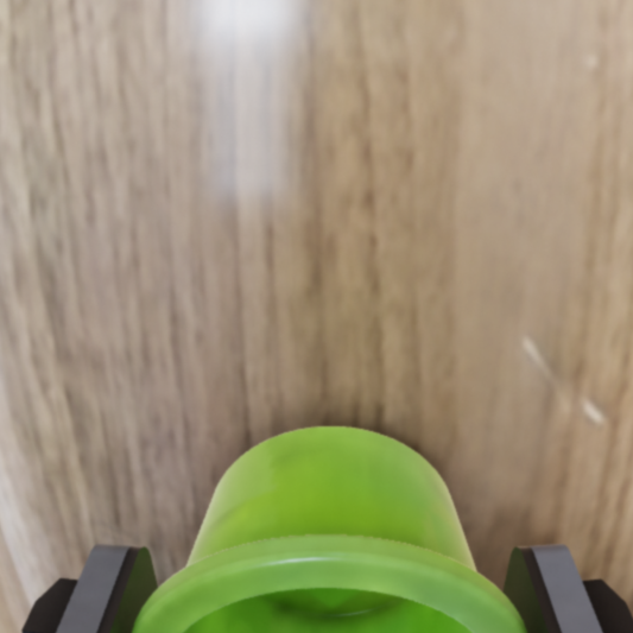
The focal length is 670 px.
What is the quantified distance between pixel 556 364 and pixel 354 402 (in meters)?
0.035

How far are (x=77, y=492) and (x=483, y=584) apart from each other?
0.086 metres

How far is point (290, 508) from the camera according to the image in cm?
7.9

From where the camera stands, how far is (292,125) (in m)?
0.096

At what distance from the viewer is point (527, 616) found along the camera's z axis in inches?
3.00

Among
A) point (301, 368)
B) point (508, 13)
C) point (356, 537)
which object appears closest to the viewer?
point (356, 537)

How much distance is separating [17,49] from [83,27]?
0.012m

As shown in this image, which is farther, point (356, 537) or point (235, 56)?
point (235, 56)

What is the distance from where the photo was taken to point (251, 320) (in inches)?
4.25

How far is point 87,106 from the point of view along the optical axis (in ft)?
0.314

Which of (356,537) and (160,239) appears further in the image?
(160,239)

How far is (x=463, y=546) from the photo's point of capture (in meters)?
0.084

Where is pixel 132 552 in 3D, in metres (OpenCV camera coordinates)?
(-0.024, 0.031, 0.082)

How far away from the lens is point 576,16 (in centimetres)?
8.8

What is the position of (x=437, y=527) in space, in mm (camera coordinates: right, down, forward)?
(15, 27, 81)

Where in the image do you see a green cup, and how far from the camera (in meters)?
(334, 628), 0.108 meters

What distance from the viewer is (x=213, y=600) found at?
0.067 meters

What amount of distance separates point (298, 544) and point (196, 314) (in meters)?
0.051
